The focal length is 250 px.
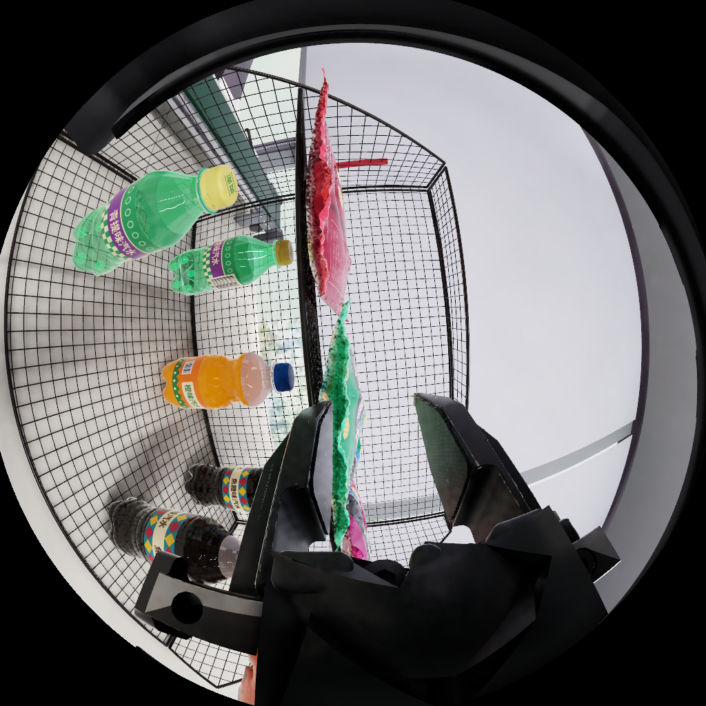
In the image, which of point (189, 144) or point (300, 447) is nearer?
point (300, 447)

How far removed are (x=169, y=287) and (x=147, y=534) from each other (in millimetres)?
271

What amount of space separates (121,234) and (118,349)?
0.125 meters

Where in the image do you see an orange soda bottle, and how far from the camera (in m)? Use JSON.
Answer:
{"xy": [221, 389], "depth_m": 0.224}

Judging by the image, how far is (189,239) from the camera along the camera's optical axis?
0.939 ft

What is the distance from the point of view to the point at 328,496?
0.068 meters

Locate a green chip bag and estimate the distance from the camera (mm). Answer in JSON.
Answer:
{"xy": [343, 397], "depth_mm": 130}

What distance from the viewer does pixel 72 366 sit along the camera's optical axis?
4.34 inches

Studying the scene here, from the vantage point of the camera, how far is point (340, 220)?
160 mm

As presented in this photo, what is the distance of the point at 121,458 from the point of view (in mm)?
149

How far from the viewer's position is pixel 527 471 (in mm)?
744

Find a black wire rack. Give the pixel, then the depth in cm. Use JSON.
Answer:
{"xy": [300, 254], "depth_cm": 12.4}

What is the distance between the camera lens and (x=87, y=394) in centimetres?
12.4

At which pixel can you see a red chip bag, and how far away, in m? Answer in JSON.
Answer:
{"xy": [332, 289], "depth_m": 0.160}

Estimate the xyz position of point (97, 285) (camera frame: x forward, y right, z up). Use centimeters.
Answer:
(13.7, -22.9, 6.1)

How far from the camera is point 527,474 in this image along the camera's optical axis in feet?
2.445

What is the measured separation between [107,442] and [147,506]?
2.64 inches

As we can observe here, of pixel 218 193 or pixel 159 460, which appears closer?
pixel 218 193

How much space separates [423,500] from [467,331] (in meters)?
0.741

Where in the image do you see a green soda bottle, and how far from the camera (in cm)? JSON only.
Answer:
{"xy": [124, 226], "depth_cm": 9.7}

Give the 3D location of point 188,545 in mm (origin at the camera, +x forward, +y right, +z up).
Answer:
(103, -105, -123)

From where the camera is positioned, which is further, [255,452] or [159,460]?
[255,452]
